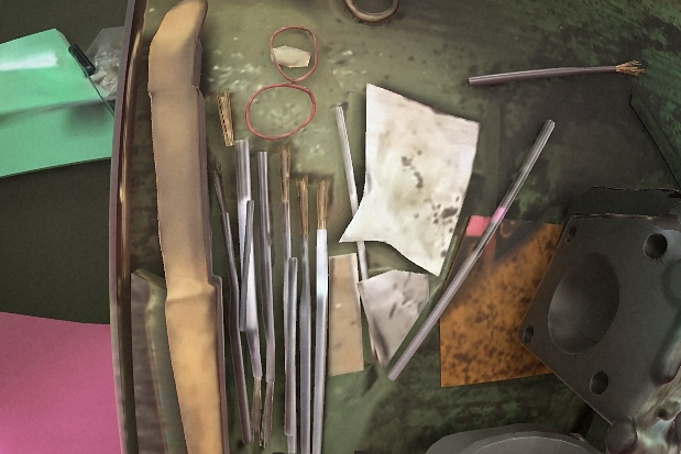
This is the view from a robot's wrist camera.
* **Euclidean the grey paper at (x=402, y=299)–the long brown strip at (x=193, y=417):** 11.4 cm
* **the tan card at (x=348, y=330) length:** 6.0 cm
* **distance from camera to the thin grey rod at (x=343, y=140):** 19.0 cm
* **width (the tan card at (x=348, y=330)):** 1.6 cm
